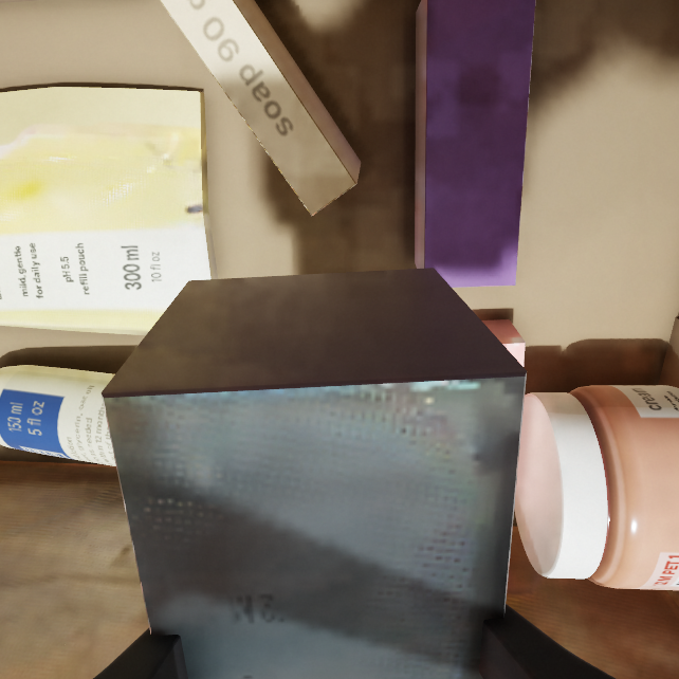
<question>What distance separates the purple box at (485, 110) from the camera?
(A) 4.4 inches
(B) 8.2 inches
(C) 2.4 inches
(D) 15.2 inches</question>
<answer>B</answer>
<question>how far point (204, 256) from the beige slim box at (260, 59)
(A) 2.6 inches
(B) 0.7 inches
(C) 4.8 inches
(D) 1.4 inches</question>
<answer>C</answer>
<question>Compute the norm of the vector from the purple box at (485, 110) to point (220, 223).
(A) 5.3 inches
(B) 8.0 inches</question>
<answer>A</answer>
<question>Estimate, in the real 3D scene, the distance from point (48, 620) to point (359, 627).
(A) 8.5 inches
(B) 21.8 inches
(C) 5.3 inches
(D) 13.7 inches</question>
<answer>A</answer>
